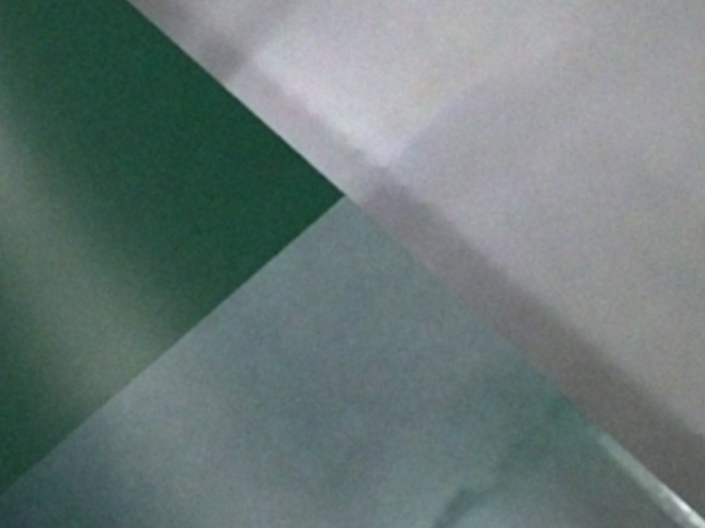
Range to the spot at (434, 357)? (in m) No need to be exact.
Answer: 0.61
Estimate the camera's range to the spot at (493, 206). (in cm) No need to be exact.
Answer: 165
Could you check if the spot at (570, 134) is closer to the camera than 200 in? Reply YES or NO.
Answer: YES
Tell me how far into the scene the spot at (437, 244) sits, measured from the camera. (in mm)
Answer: 1650
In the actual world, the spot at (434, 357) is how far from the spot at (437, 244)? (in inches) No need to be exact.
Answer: 41
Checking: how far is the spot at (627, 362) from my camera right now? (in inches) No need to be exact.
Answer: 57
